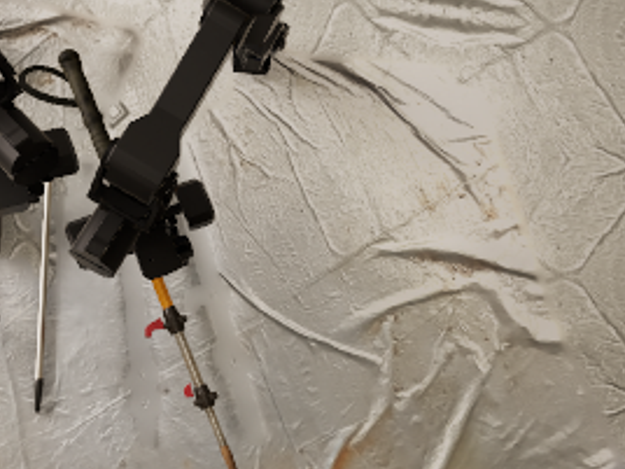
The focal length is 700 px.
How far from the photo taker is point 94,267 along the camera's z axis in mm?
768

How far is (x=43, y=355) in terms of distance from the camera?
1.018 metres

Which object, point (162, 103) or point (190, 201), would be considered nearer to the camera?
point (162, 103)

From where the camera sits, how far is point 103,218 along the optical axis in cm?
75.8

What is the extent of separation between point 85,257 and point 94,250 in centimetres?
3.4

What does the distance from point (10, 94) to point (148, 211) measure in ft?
0.594

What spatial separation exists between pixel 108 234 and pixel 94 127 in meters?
0.287

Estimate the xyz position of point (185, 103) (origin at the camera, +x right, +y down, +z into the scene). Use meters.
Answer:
(-0.135, -0.136, 0.742)

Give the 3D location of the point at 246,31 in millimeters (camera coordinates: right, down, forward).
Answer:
(-73, -216, 768)

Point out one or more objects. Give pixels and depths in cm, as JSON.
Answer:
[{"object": "orange trekking pole", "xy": [169, 316], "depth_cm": 94.5}]

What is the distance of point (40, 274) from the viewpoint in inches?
41.12

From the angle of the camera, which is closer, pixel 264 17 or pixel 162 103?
pixel 162 103

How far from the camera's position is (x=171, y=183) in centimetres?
73.1

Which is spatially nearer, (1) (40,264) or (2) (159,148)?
(2) (159,148)

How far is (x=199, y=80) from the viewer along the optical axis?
0.748m

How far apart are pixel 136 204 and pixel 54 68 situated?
19.58 inches

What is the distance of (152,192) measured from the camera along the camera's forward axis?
724mm

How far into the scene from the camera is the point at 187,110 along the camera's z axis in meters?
0.742
